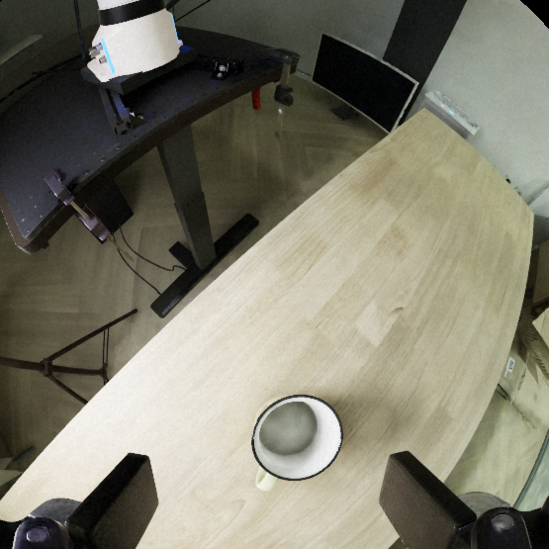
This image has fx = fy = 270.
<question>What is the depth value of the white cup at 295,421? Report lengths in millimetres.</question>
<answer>The z-distance from the camera to the white cup at 295,421 is 305 mm.</answer>
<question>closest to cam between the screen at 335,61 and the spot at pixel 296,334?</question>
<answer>Of the two, the screen at 335,61 and the spot at pixel 296,334, the one nearest the camera is the spot at pixel 296,334.</answer>
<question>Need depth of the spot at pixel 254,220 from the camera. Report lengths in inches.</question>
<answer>From the viewpoint of this photo, the spot at pixel 254,220 is 46.8 in away.</answer>
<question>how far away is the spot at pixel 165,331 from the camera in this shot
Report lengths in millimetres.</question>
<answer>The spot at pixel 165,331 is at a depth of 340 mm.</answer>
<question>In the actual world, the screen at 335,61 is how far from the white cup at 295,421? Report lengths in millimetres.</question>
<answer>As the crow flies, the screen at 335,61 to the white cup at 295,421 is 1900 mm.</answer>
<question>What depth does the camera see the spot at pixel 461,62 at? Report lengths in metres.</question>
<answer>The depth of the spot at pixel 461,62 is 0.950 m.</answer>
